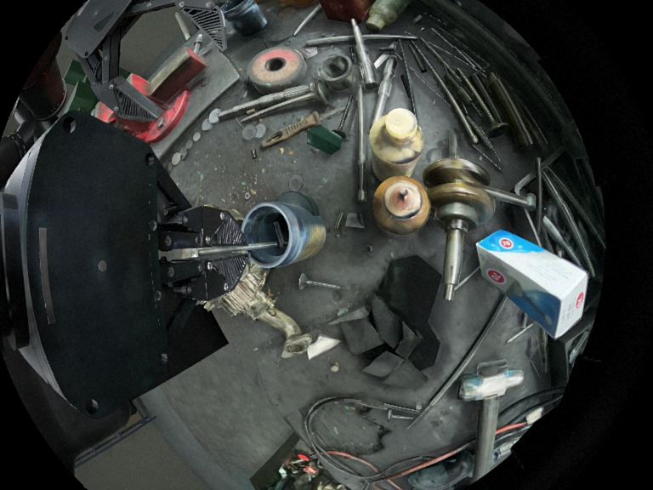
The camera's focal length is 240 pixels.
[request] depth from camera for the crankshaft at (452, 209)
(A) 14.4 inches
(B) 8.6 inches
(C) 5.1 inches
[reply] (B) 8.6 inches
[request] Is the black angular sheet at (405, 350) less than 20 inches away from where the picture was taken?
(A) No
(B) Yes
[reply] (B) Yes
[request] Give the depth of the white scrap at (325, 343) relative to the camera.
(A) 7.0 inches
(B) 23.8 inches
(C) 12.9 inches
(D) 3.8 inches
[reply] (C) 12.9 inches
[request] what is distance of the hammer at (488, 393) to the camera
(A) 4.5 inches
(B) 1.2 inches
(C) 8.9 inches
(D) 2.3 inches
[reply] (C) 8.9 inches
[request] Please determine how far apart the crankshaft at (452, 209) and the grinding wheel at (266, 59) are.
(A) 3.9 inches
(B) 14.8 inches
(C) 9.5 inches
(D) 6.1 inches
[reply] (B) 14.8 inches
[request] farther from camera: the grinding wheel at (266, 59) or pixel (561, 173)?
(A) pixel (561, 173)
(B) the grinding wheel at (266, 59)
[reply] (B) the grinding wheel at (266, 59)
[request] Would you say pixel (512, 249) lies more than 20 inches from where the camera is?
(A) Yes
(B) No
[reply] (B) No
